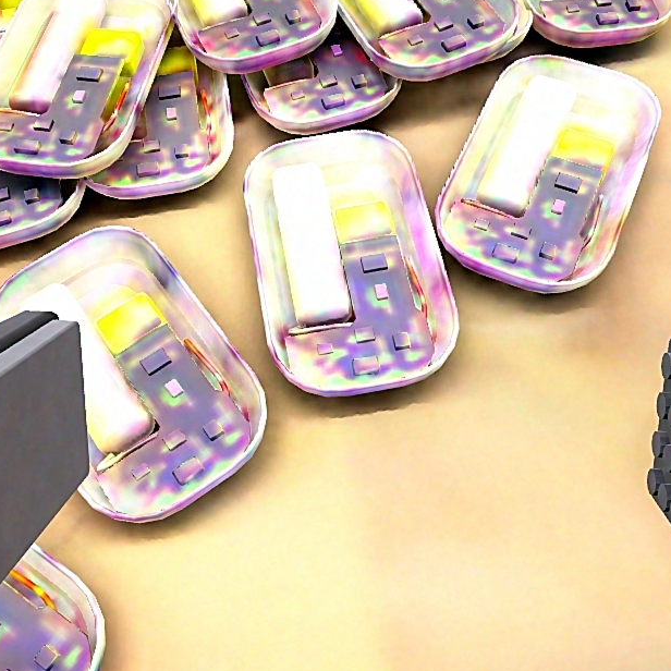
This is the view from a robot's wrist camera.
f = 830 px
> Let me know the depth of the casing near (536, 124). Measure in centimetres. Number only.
25
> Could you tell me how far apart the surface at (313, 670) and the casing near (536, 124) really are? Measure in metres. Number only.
0.17
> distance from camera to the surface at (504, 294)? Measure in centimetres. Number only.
24
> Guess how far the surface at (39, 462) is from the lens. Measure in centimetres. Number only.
9
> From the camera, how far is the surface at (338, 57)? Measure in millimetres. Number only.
272
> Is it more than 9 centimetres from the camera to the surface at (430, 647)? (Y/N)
Y.
